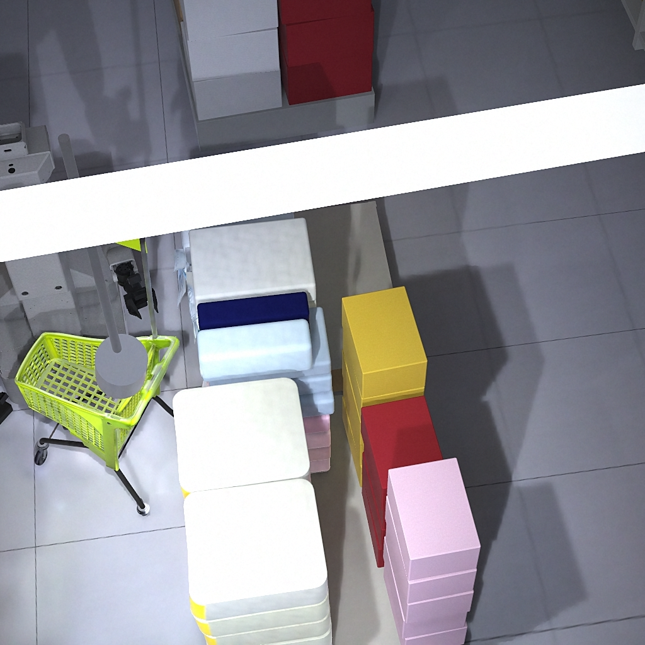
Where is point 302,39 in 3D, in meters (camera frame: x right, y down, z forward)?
(-0.085, -1.181, 5.776)

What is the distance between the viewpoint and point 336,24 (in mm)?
5749

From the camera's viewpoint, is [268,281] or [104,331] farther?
[104,331]

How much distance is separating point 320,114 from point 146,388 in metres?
1.990

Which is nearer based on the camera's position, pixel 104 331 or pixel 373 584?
pixel 373 584

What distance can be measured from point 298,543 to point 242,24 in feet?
8.004

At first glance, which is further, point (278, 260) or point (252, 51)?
point (252, 51)

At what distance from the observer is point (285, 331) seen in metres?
4.404

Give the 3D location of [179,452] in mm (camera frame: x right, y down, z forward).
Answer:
(-441, 400, 4257)

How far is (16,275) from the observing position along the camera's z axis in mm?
4840

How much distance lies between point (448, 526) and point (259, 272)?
3.509 ft

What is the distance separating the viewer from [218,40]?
568.5 cm

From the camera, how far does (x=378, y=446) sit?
4.443 metres

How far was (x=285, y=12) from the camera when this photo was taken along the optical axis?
5.647 meters

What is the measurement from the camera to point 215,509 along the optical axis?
13.626 ft

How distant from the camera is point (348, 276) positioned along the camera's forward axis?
220.44 inches

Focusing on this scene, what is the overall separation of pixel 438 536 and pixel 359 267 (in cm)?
176.4
